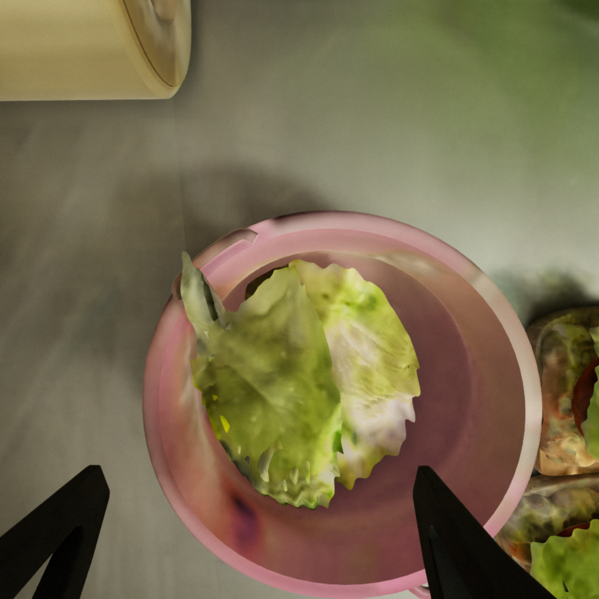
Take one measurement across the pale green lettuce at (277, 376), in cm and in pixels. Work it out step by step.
True span ~ 6.1 cm
Edge pixels: (196, 388), (330, 369)
Span in pixels = sqrt((330 - 196)**2 + (388 - 369)**2) = 135 px
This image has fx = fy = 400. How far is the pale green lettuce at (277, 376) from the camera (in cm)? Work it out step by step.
Depth = focal length * true span / span in pixels = 400 * 6.1 / 135 = 18.1 cm
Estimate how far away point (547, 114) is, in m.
0.226
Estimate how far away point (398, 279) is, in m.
0.210
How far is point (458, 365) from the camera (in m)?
0.205
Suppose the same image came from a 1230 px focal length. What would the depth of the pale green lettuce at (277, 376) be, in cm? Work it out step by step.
Depth = focal length * true span / span in pixels = 1230 * 6.1 / 135 = 55.6 cm
